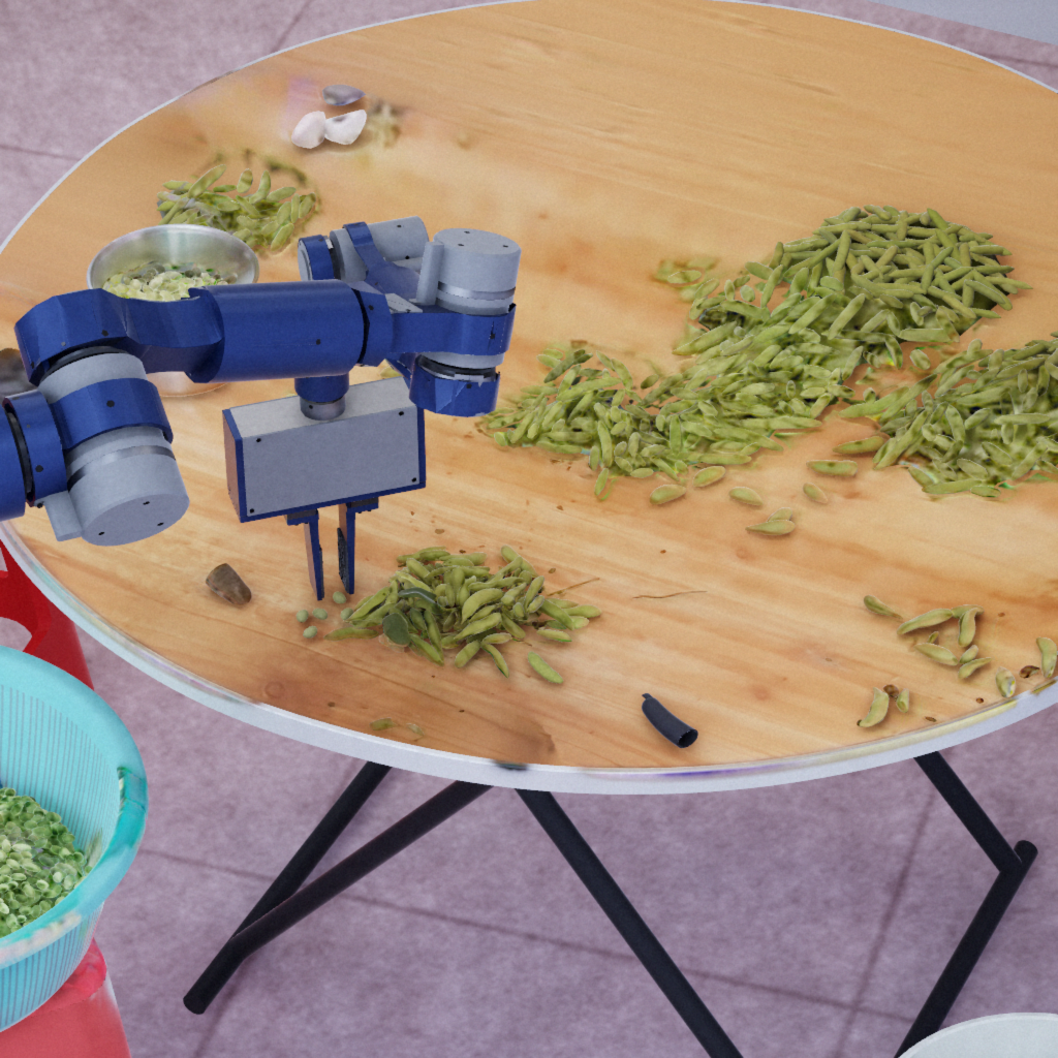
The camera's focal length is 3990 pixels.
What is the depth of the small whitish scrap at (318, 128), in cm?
377.1
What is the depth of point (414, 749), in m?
3.117
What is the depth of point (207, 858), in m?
4.107
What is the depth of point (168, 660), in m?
3.205
